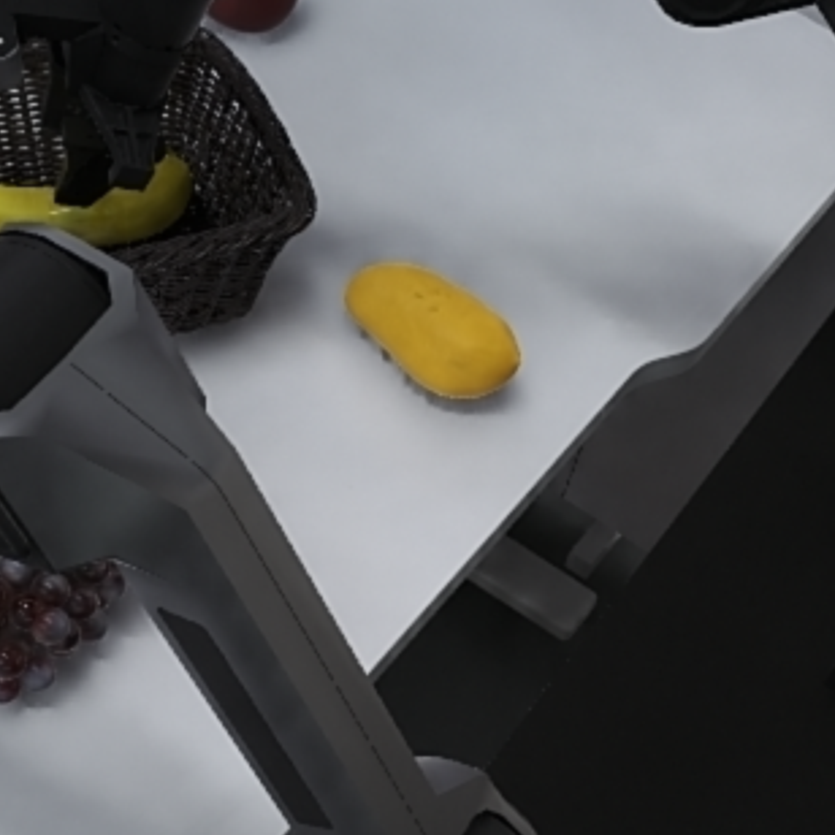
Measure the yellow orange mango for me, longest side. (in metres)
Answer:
0.111
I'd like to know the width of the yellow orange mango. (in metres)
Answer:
0.060
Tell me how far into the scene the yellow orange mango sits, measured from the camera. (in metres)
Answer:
1.012
